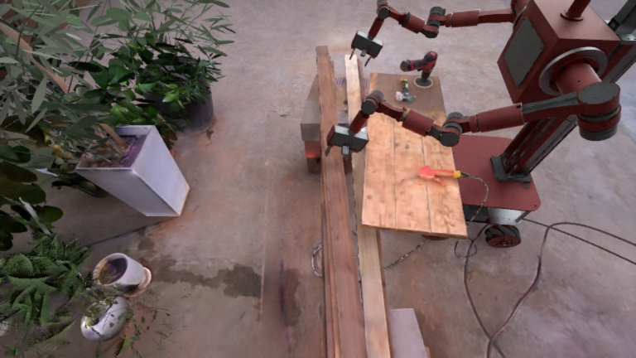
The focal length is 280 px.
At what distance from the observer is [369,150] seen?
1.23 m

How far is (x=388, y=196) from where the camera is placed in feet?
3.57

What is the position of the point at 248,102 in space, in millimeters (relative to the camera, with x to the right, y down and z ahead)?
(-648, -718, 2590)

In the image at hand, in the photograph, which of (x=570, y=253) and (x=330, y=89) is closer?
(x=330, y=89)

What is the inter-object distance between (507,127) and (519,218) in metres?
0.96

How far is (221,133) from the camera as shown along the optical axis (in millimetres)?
2368

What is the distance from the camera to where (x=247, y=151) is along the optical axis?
88.10 inches

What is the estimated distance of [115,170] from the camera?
55.33 inches

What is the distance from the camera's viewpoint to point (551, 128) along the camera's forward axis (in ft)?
4.17

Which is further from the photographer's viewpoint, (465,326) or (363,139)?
(465,326)

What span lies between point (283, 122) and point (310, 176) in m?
0.65

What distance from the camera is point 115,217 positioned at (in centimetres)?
192.3

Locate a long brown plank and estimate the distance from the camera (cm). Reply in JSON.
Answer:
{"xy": [344, 281], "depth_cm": 95.4}

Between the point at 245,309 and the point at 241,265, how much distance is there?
25.6 centimetres

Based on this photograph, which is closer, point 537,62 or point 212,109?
point 537,62

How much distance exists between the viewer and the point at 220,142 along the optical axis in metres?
2.30

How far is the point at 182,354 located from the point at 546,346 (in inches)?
73.45

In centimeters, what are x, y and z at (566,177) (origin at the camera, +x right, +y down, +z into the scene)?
(179.0, -0.9, 198.7)
